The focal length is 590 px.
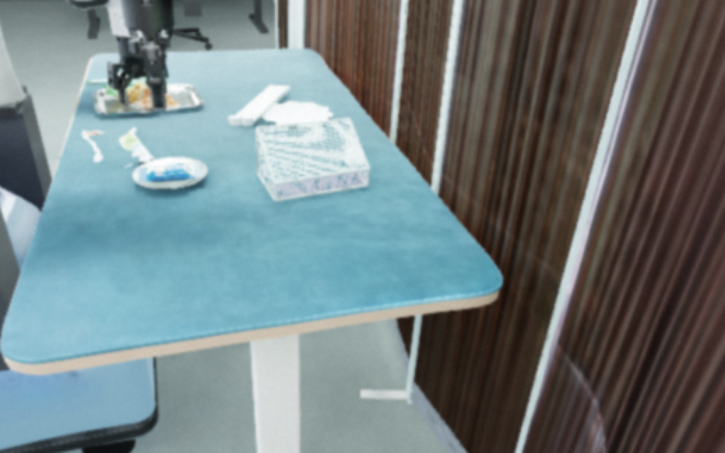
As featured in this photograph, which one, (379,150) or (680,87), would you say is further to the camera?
(379,150)

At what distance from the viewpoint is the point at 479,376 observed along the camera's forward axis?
128.0 centimetres

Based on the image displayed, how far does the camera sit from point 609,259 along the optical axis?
852 mm

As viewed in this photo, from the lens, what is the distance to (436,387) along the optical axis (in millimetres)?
1464

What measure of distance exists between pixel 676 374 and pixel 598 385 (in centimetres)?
21.3

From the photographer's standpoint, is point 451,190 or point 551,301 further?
point 451,190

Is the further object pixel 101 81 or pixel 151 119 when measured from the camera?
pixel 101 81

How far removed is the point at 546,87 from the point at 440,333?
0.661 meters

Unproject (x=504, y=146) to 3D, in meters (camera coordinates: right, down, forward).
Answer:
(0.255, -0.144, 1.068)

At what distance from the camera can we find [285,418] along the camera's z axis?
110.6 centimetres

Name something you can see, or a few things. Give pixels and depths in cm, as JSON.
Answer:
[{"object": "long white slab", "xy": [250, 115], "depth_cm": 137.6}, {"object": "blue cookie packet", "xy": [166, 172], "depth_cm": 108.4}]

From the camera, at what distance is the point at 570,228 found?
0.970 meters

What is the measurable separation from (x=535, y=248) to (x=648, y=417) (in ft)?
1.208

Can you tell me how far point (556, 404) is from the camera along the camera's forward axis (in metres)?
1.022

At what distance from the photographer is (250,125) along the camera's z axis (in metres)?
1.346

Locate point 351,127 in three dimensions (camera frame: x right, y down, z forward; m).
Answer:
(-0.022, -0.193, 1.163)

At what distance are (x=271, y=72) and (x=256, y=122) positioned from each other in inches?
15.94

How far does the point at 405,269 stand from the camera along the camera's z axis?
893 mm
